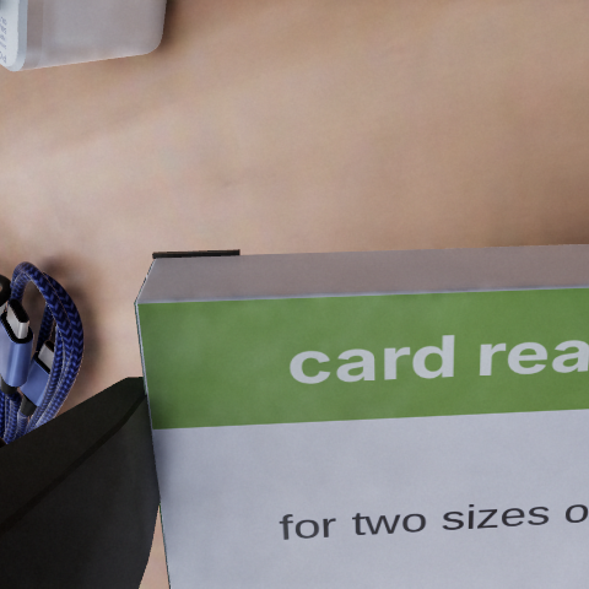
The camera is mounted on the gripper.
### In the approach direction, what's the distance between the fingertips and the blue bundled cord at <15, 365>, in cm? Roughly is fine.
13 centimeters

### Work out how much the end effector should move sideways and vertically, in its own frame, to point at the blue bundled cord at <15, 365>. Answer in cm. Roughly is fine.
Left by 11 centimeters, down by 6 centimeters

